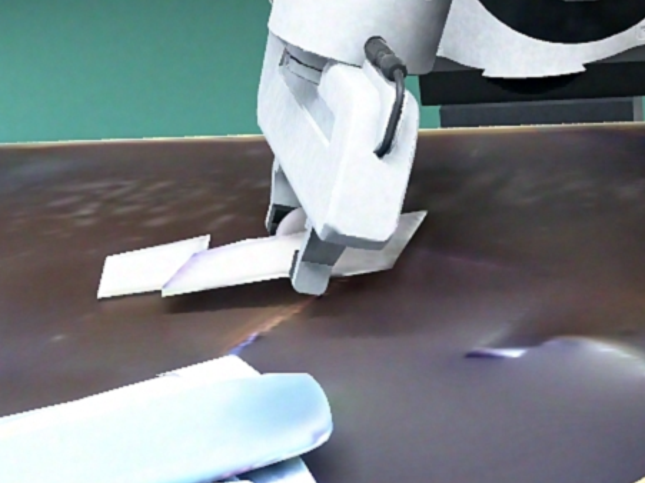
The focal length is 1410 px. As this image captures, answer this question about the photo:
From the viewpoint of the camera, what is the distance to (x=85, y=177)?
99.5 centimetres

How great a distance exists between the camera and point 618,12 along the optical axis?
0.59m

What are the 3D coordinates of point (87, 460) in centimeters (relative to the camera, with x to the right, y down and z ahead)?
(-8.9, 8.3, 53.3)

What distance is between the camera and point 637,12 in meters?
0.60

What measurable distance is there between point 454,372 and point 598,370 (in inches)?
2.64

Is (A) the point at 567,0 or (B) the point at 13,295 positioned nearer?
(A) the point at 567,0

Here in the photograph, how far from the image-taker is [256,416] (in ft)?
1.87

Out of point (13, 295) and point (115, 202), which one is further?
point (115, 202)

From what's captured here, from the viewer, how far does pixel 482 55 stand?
3.386ft

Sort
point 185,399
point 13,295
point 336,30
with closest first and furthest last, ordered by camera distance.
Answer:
point 185,399, point 336,30, point 13,295

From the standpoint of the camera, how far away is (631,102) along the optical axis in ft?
3.30

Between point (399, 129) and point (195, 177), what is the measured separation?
13.66 inches

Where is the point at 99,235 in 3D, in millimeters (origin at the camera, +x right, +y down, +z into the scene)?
(-141, -4, 890)

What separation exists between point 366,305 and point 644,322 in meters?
0.15

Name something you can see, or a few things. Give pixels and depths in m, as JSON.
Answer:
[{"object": "white paper scrap", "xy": [269, 260], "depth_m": 0.760}]

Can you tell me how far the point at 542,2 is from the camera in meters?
0.59

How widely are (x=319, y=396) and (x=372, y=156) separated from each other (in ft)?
0.40

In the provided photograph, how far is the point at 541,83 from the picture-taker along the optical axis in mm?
1026
